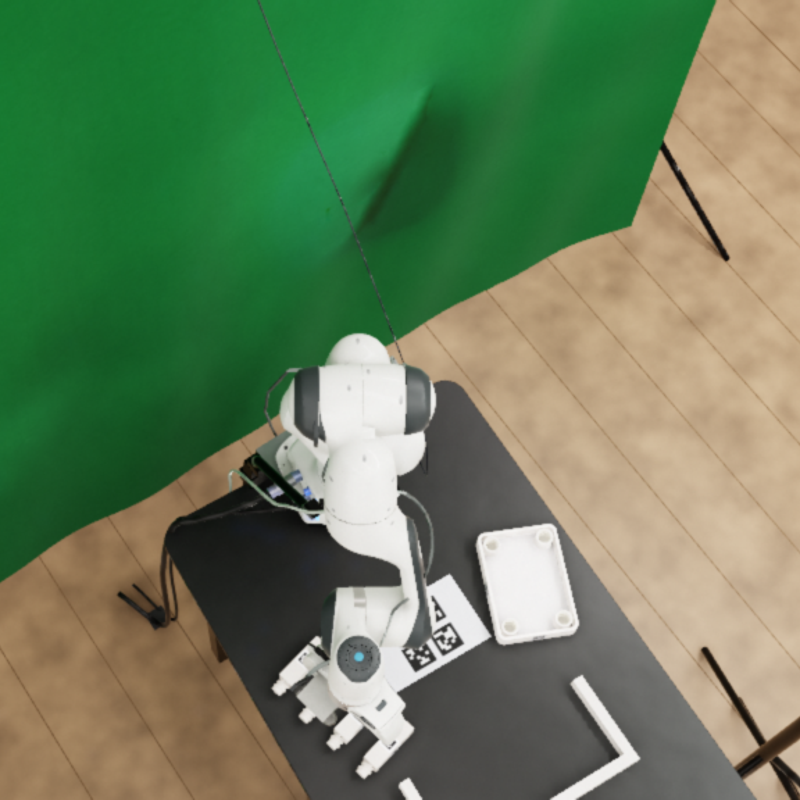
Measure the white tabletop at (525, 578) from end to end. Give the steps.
Real span ≈ 21.6 cm
Edges: (515, 529), (539, 638)
Span in the image = sqrt((539 - 515)^2 + (638 - 529)^2) = 112 px
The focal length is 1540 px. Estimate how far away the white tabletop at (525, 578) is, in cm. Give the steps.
Depth = focal length * real span / span in the image = 1540 * 21.6 / 112 = 297.0 cm
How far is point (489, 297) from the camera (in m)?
3.989
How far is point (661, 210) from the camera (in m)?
4.093
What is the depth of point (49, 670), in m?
3.589
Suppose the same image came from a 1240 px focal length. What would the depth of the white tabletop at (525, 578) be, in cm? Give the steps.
Depth = focal length * real span / span in the image = 1240 * 21.6 / 112 = 239.1 cm
